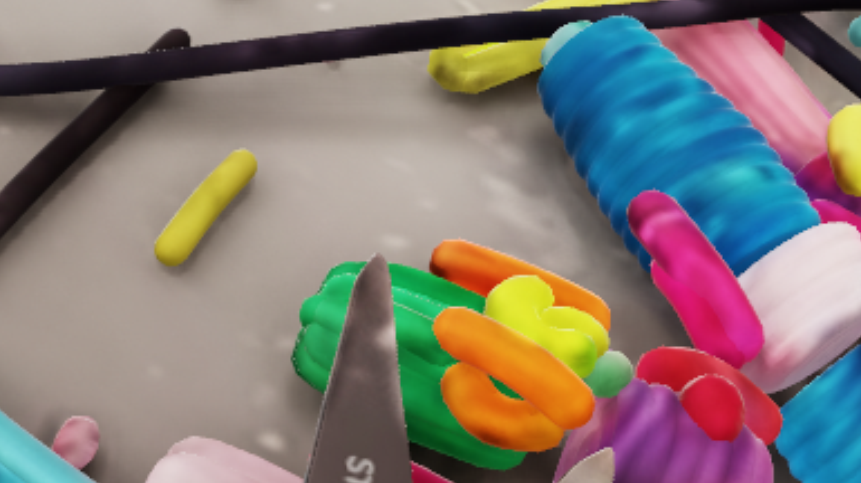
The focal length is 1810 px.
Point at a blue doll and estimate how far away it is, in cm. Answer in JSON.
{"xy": [774, 256], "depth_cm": 30.4}
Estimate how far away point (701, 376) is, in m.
0.280
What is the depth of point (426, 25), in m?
0.334
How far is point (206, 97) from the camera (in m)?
0.330
